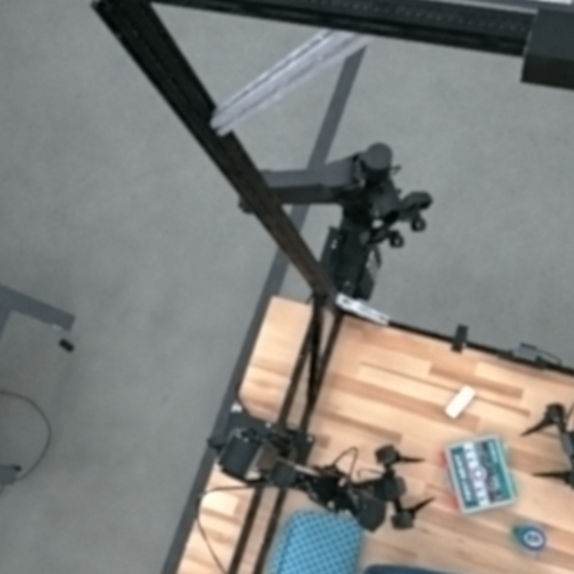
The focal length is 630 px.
1. Estimate depth: the spot at pixel x=345, y=391. Report lengths in metres.
Around 1.5 m.
2. Can you tell how far the blue patterned cloth bag near x=300, y=551 is from the camera? Report lengths in metres.
Around 1.3 m.
3. Work out how far the spot at pixel x=147, y=350 is from the blue patterned cloth bag near x=300, y=551. Report lengths in metres.
Around 1.4 m.
4. Compute the depth of the spot at pixel x=259, y=261 in camera coordinates. Report lengths in metres.
Around 2.5 m.
5. Tell me the distance from the viewpoint to the spot at pixel x=485, y=488. Report lengths in metres.
Around 1.3 m.
6. Is it more than 6 m from the camera to the spot at pixel x=204, y=283? Return a boolean.
False
